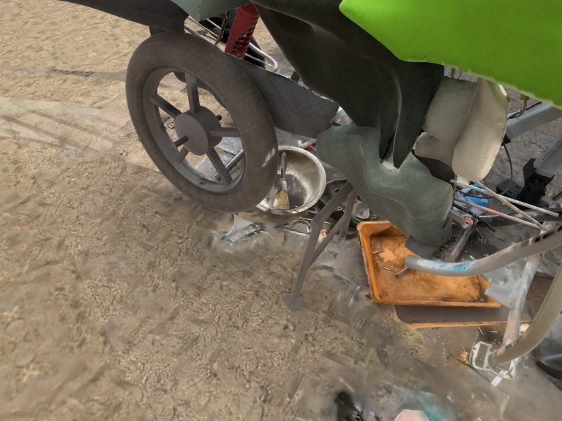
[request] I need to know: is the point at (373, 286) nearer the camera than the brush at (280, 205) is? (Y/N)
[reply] Y
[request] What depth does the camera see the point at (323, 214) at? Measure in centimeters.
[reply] 100 cm
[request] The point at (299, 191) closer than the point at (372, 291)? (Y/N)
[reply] N
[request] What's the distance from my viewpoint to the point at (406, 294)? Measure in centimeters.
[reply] 121 cm
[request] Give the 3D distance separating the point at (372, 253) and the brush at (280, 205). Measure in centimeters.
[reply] 34 cm
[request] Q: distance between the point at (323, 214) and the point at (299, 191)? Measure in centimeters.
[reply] 49 cm
